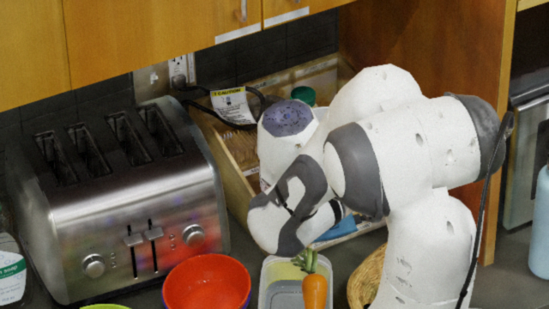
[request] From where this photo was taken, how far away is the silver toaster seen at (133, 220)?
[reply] about 2.72 m
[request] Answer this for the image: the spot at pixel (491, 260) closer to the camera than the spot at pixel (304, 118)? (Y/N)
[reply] N
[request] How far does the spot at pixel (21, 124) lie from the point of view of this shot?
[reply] about 2.86 m
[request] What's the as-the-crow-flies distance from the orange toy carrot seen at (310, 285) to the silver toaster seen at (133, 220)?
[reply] about 0.29 m
